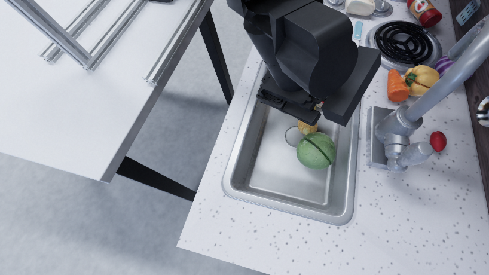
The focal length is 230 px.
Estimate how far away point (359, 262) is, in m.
0.277
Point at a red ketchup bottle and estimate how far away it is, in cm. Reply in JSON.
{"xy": [425, 15], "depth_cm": 43.6}
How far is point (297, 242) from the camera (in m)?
0.287
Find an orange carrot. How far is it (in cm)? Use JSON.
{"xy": [399, 85], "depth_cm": 36.2}
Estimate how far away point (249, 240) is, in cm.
28.9
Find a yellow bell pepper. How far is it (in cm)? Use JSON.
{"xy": [427, 76], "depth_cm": 34.7}
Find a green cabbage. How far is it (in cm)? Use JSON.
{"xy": [329, 149], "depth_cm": 35.7}
